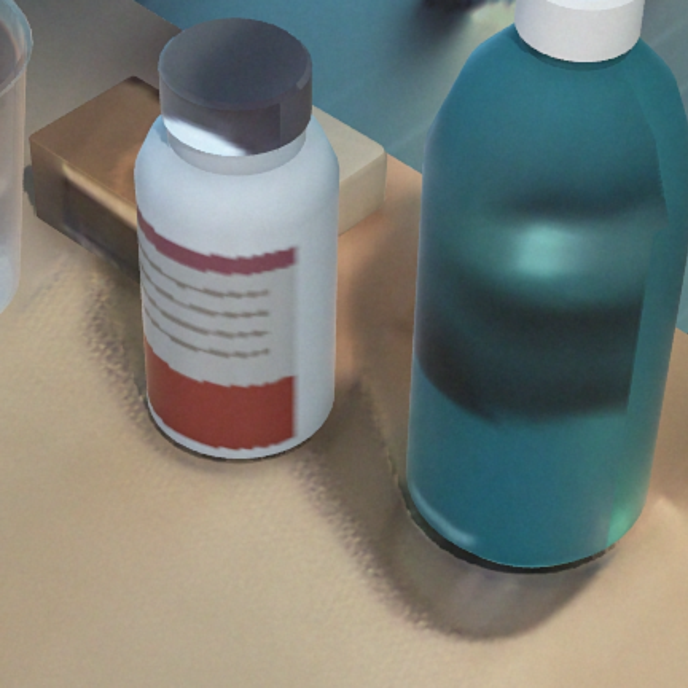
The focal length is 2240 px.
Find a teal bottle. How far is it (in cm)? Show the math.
Location: (551, 322)
Endpoints: (415, 283), (678, 313)
Size in the image = sqrt((678 - 415)^2 + (313 - 283)^2) = 265 px
Real size: about 7.4 cm
Depth = focal length * real size / size in the image = 2240 * 7.4 / 265 = 62.6 cm
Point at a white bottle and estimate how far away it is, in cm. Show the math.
Location: (226, 277)
Endpoints: (140, 286), (337, 286)
Size in the image = 337 - 140 = 197 px
Real size: about 5.8 cm
Depth = focal length * real size / size in the image = 2240 * 5.8 / 197 = 65.9 cm
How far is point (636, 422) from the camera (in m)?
0.648
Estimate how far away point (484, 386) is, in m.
0.625
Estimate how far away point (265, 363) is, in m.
0.672
